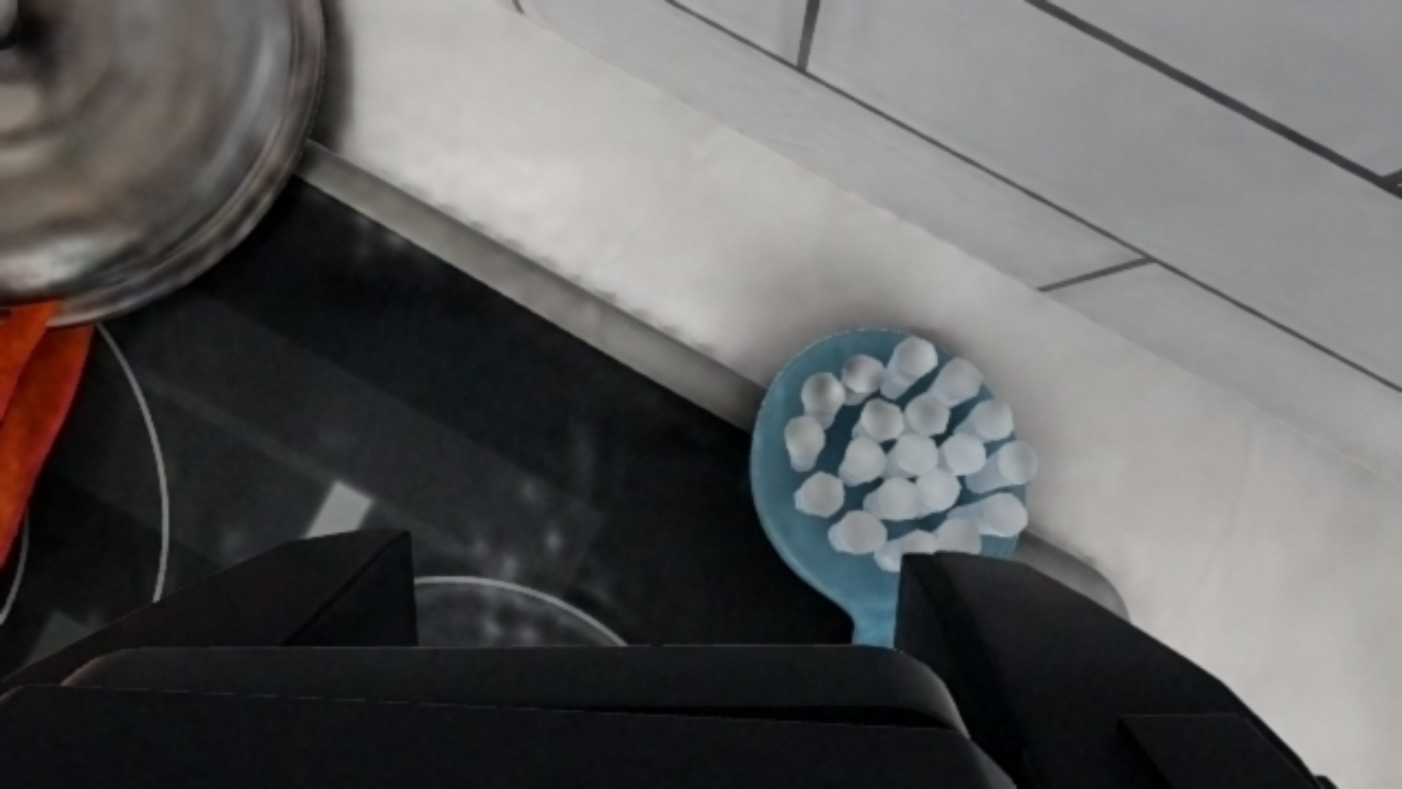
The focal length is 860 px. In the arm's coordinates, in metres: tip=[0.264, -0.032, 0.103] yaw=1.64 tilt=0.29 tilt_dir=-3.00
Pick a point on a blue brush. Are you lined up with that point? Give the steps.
Blue brush: at (866, 474)
Where the gripper would land: (671, 548)
Error right in the picture ≈ 0.027 m
Error up in the picture ≈ 0.014 m
Picture right, in the arm's axes = (cos(yaw), sin(yaw)) = (cos(1.64), sin(1.64)) = (-0.069, 0.998)
Picture up, in the arm's axes = (-sin(yaw), cos(yaw)) = (-0.998, -0.069)
Move = error right × picture right + error up × picture up = 0.027 × (-0.069, 0.998) + 0.014 × (-0.998, -0.069) = (-0.016, 0.026) m
New position = tip + move = (0.264, -0.032) + (-0.016, 0.026) = (0.248, -0.006) m
Distance to move = √((-0.016)² + 0.026²) = 0.031 m
Lined up (within 0.02 m)? 0.031 ≥ 0.02, so no
